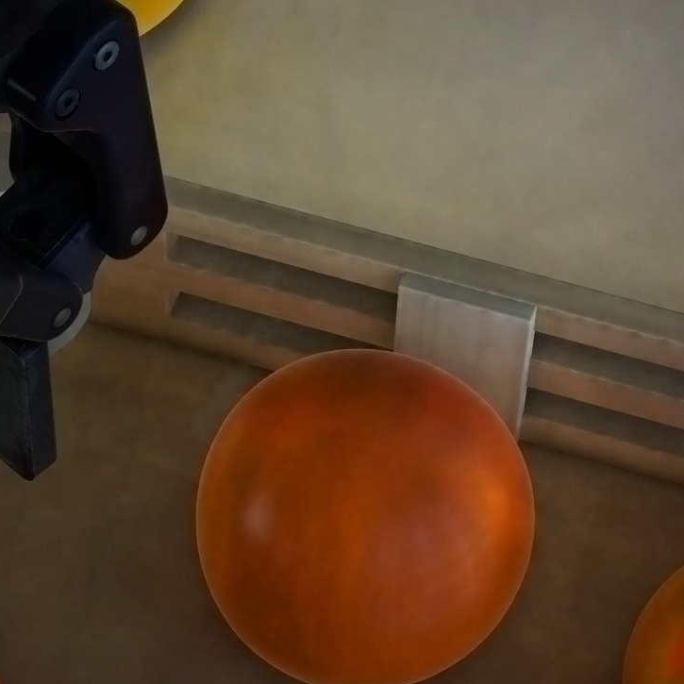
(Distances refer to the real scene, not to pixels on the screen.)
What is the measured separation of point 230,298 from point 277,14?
0.414ft

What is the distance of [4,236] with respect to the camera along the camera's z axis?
1.552 feet

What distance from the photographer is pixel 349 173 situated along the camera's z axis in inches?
28.14

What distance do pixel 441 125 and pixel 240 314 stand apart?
0.093 meters

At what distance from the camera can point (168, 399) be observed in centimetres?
66.0

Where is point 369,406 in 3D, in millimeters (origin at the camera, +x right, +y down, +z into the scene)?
(5, 13, 564)

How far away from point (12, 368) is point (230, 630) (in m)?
0.155

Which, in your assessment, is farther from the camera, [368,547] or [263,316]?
[263,316]

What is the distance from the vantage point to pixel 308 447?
1.842ft

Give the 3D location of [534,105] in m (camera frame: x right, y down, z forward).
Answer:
(0.050, -0.062, 0.732)

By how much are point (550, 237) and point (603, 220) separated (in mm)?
15

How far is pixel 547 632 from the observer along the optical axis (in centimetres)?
62.3

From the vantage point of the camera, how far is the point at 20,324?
0.462m

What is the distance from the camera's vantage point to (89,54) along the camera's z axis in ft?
1.417

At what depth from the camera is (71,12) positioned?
1.419ft

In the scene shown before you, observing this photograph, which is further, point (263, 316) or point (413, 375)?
point (263, 316)
